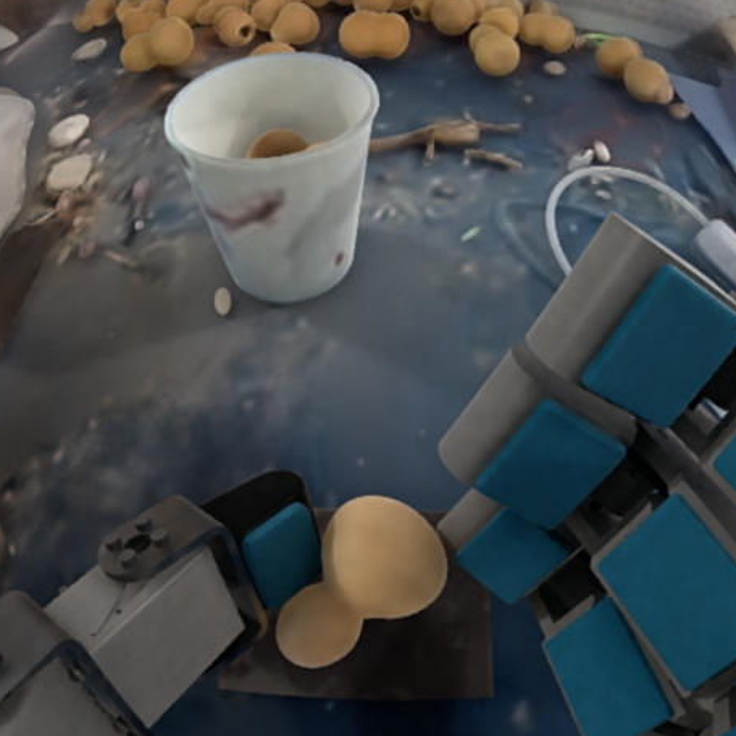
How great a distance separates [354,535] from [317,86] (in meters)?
0.162

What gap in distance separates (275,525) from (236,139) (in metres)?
0.156

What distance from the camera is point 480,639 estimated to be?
0.152m

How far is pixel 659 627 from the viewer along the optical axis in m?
0.083

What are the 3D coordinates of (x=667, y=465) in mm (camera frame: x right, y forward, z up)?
(55, 92, -18)

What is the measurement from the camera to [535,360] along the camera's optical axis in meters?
0.097

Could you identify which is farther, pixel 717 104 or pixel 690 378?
pixel 717 104

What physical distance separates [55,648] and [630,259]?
0.358 feet

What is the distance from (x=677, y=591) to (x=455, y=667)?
0.087 meters

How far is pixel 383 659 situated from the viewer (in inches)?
5.90

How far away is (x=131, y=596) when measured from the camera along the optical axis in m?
0.096

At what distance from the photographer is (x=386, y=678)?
5.78 inches

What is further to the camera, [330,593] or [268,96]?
[268,96]

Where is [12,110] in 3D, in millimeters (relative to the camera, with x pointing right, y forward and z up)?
(-218, 266, 152)

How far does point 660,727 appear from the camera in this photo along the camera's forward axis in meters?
0.088

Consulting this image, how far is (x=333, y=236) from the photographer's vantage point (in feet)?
0.636

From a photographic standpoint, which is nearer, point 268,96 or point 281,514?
point 281,514
